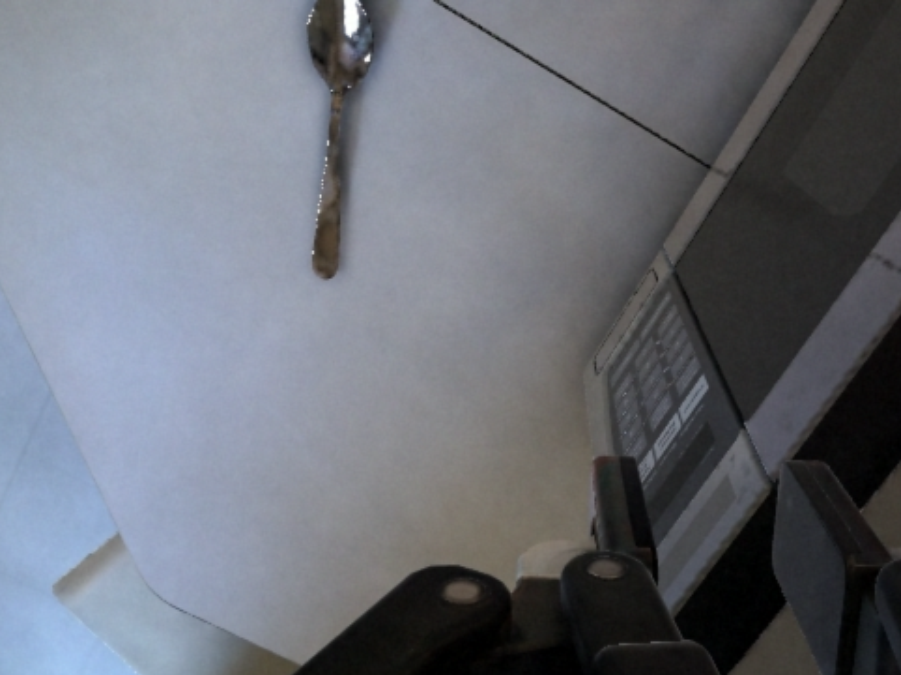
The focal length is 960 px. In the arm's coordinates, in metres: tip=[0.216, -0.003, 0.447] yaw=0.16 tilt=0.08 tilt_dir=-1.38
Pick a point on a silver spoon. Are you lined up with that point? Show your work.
Silver spoon: pixel (326, 27)
Going straight down, the gripper lands at: (585, 137)
Error right in the picture ≈ -0.143 m
Error up in the picture ≈ 0.058 m
Picture right, in the arm's axes = (cos(yaw), sin(yaw)) = (cos(0.16), sin(0.16)) = (0.987, 0.159)
Picture up, in the arm's axes = (-sin(yaw), cos(yaw)) = (-0.159, 0.987)
Move = error right × picture right + error up × picture up = -0.143 × (0.987, 0.159) + 0.058 × (-0.159, 0.987) = (-0.150, 0.035) m
Target = tip + move = (0.216, -0.003) + (-0.150, 0.035) = (0.066, 0.032) m
Length of the move = √((-0.150)² + 0.035²) = 0.154 m
Lined up (within 0.02 m)? 0.154 ≥ 0.02, so no
